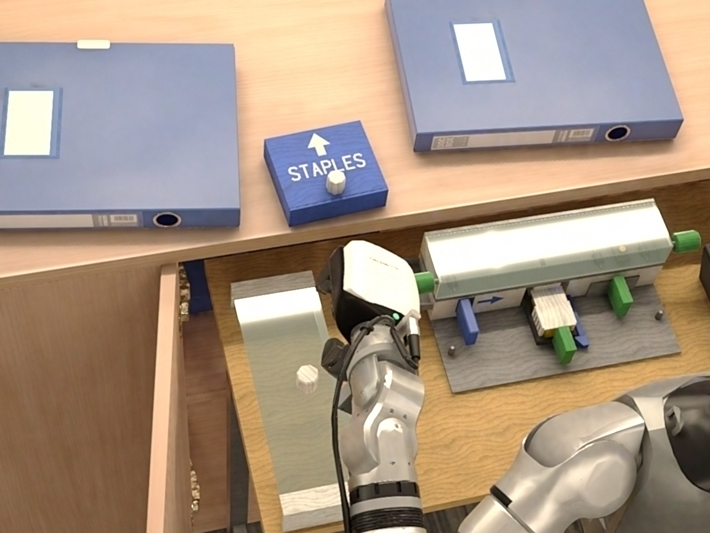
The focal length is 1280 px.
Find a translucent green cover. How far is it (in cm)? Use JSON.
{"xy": [499, 259], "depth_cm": 142.7}
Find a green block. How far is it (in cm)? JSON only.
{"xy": [624, 298], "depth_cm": 147.0}
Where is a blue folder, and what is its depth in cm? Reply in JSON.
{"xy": [128, 108], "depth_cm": 140.4}
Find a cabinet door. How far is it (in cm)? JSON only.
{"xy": [171, 506], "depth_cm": 135.8}
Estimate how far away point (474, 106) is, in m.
1.459
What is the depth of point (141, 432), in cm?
170.3
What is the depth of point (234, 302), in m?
1.447
